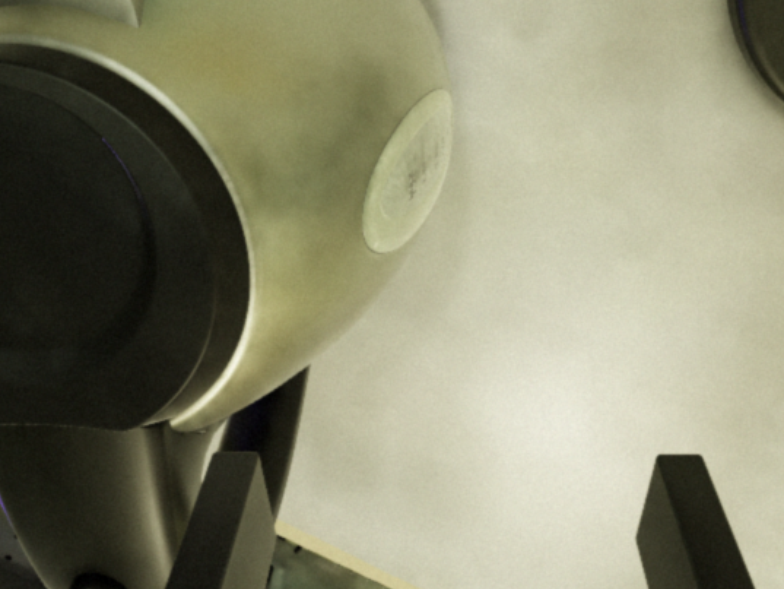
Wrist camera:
Relative to my fingers, the spot at (422, 276) is on my left.
The distance separating the spot at (565, 266) from the fingertips is 24.2 centimetres.
The TCP must translate sideways to align with the spot at (482, 84), by 1.8 centimetres to the right.
